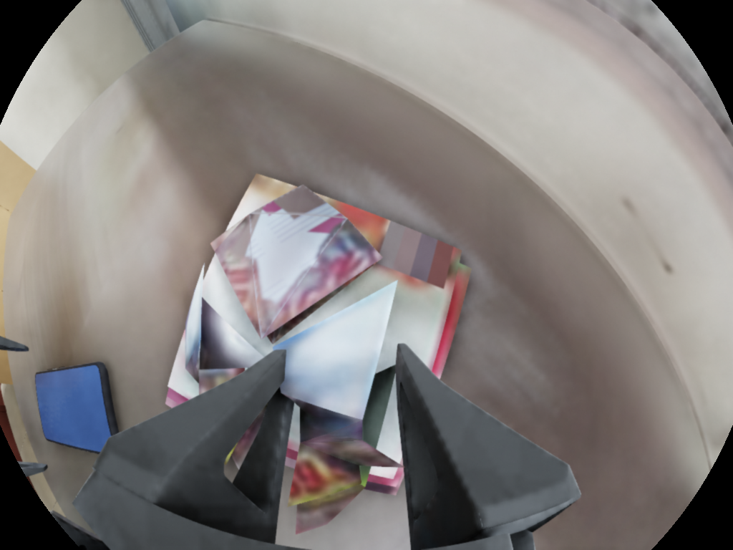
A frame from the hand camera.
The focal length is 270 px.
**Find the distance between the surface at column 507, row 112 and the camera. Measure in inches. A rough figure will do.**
Approximately 6 in

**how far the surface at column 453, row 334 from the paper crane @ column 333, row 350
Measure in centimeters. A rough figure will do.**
Approximately 7 cm

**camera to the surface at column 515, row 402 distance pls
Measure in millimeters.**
Approximately 130 mm

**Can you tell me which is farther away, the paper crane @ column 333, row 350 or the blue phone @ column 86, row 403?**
The blue phone

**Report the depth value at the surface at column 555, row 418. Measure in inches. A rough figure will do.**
Approximately 5 in

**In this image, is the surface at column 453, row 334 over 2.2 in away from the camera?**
Yep

